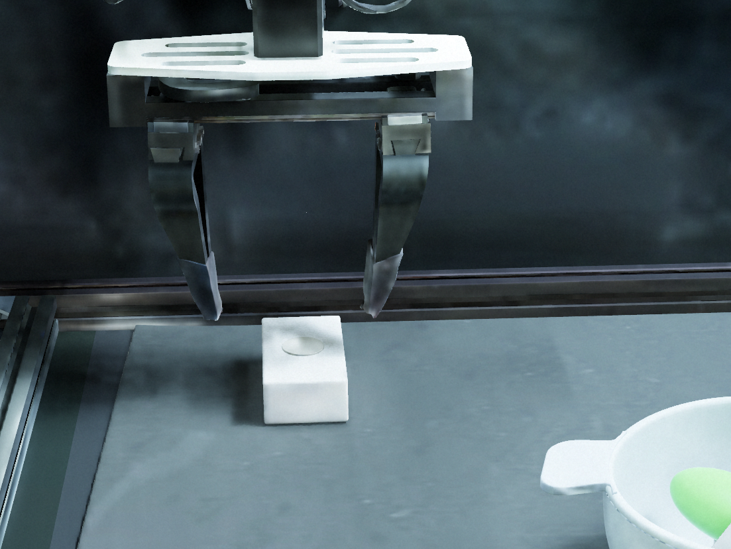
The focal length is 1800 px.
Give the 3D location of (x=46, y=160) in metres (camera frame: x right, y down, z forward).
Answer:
(-0.153, -0.055, 0.865)

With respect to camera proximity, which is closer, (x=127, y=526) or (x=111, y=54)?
(x=127, y=526)

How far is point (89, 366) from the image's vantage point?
83.6cm

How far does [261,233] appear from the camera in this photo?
885mm

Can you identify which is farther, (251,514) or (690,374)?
(690,374)

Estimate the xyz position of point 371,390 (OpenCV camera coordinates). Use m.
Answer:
(0.003, 0.052, 0.809)

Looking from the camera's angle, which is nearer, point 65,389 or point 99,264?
point 65,389

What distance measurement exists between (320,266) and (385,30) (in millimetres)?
126

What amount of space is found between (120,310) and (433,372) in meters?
0.161

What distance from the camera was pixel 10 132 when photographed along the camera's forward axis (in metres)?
0.859

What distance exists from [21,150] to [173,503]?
22.8cm

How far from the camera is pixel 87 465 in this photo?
74.7cm

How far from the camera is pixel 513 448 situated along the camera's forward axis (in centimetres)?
75.7

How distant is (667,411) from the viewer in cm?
66.5

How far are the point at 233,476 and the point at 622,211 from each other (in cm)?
26.3

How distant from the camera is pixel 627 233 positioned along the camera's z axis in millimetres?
897

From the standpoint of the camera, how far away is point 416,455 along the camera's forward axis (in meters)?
0.751

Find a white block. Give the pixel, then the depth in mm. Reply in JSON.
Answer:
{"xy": [318, 365], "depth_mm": 784}
